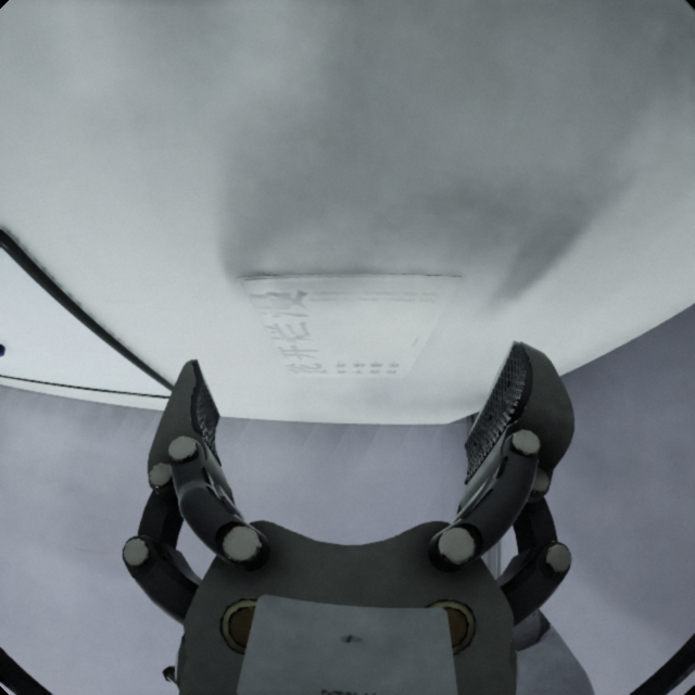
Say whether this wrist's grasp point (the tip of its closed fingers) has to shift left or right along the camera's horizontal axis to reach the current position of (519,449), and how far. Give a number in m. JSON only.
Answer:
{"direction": "right", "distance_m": 0.041}

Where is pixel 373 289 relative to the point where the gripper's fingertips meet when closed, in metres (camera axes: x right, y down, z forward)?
(0.010, -0.025, 0.009)

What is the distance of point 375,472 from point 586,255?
0.419 meters

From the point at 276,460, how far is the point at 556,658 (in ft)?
1.354

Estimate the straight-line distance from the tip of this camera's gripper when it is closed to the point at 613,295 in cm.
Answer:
14.3

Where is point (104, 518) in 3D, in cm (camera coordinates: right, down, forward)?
(-36.4, 25.7, 36.2)

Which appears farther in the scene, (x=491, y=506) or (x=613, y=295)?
(x=613, y=295)

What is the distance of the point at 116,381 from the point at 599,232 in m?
0.390

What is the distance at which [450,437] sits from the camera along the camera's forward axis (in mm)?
499

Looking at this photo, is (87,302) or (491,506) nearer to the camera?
(491,506)

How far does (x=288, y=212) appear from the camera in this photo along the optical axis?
10.0 centimetres

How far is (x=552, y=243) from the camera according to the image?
10.8cm

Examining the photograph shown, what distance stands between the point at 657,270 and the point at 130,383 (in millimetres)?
420

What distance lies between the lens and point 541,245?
110 mm

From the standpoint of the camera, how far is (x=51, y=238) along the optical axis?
0.095 m

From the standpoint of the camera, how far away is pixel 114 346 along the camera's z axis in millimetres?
191

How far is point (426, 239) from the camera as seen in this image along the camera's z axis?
0.112 meters

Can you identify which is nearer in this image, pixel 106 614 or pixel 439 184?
pixel 439 184

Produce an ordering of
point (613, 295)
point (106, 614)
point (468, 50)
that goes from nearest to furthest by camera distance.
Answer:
point (468, 50), point (613, 295), point (106, 614)

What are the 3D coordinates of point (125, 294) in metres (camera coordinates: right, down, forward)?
(-0.112, -0.027, 0.142)

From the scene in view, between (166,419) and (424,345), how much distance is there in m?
0.152

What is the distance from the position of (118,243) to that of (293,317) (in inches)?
3.56

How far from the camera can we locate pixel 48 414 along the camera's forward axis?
0.394m

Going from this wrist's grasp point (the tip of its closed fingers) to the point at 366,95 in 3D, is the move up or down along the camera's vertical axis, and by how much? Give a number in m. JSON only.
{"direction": "up", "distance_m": 0.059}

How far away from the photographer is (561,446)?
0.077 metres

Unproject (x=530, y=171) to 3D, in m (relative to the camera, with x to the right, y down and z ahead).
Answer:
(0.054, -0.052, 0.078)

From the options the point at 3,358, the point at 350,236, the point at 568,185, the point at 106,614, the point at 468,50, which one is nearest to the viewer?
the point at 468,50
